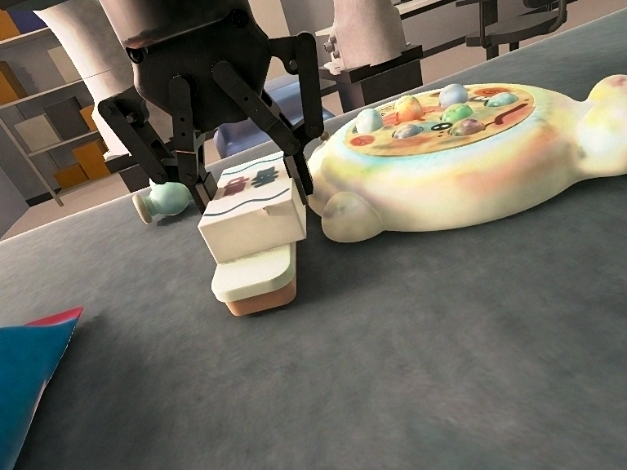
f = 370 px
* **depth order pixel x=155, y=12 vs the white soap box seen at x=236, y=222 - farther:** the white soap box seen at x=236, y=222
* **more remote of pixel x=429, y=146 and pixel x=212, y=9:** pixel x=429, y=146
* **pixel x=429, y=146 to pixel x=212, y=9 dist:** 0.154 m
* **proximity winner pixel x=237, y=18 vs pixel x=354, y=90:** pixel x=237, y=18
* **deeper object, pixel x=408, y=62 vs pixel x=17, y=397:** pixel x=408, y=62
